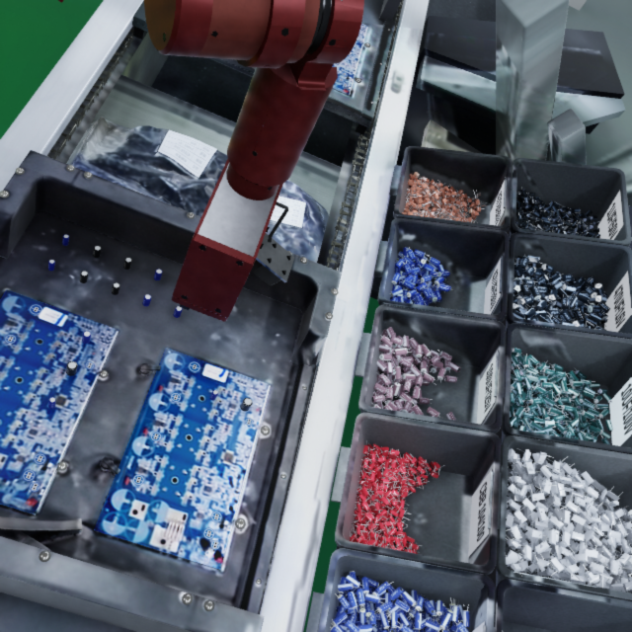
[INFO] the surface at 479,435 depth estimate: 0.60 metres.
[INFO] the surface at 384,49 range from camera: 0.95 metres.
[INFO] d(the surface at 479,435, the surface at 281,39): 0.37 metres.
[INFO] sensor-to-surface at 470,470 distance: 0.63 metres.
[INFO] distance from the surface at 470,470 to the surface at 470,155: 0.37 metres.
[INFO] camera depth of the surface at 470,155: 0.81 metres.
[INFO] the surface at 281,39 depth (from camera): 0.36 metres.
